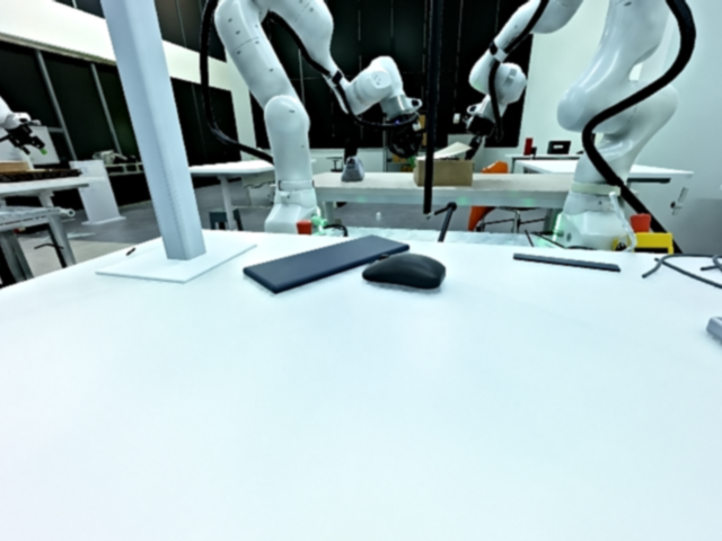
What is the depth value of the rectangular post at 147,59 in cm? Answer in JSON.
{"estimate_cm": 43.4}
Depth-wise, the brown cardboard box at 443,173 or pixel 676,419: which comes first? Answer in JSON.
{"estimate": "pixel 676,419"}
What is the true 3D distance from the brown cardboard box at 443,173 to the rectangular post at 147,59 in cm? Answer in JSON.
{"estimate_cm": 86.4}
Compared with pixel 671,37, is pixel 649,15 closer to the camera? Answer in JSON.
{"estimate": true}
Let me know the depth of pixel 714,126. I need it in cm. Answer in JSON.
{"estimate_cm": 182.5}
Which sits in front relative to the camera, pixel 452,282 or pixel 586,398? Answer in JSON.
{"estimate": "pixel 586,398"}
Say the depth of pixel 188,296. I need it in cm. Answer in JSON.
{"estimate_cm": 41.3}
